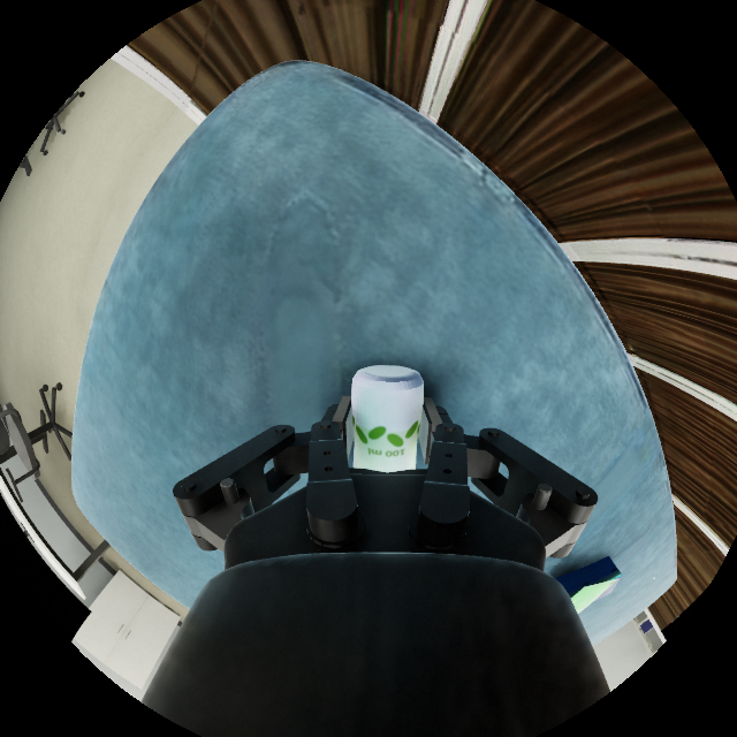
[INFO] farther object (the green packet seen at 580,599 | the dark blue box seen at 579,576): The dark blue box
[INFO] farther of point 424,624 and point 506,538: Point 506,538
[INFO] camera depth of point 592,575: 0.187 m
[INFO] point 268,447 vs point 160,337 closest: Point 268,447
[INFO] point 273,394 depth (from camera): 0.167 m
